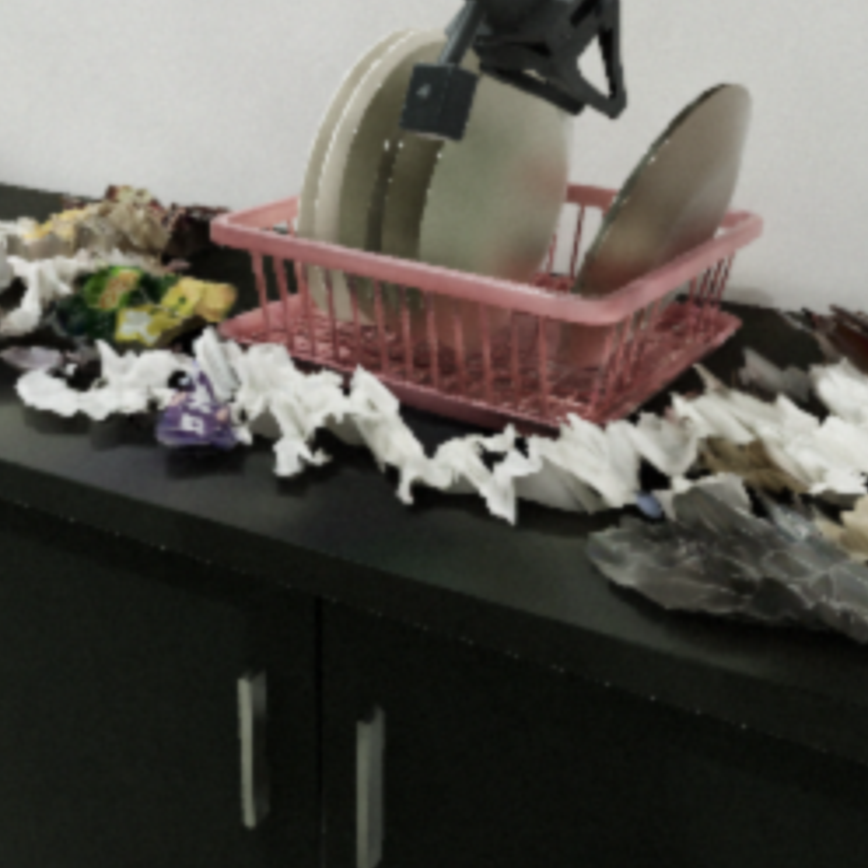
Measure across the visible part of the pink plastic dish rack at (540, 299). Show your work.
Real size: about 38.2 cm
Opposite edges: (252, 252), (713, 326)
Apparent size = sqrt((713 - 252)^2 + (326 - 252)^2) = 467 px
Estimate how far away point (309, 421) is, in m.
0.842
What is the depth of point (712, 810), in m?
0.704
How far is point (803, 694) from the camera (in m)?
0.621
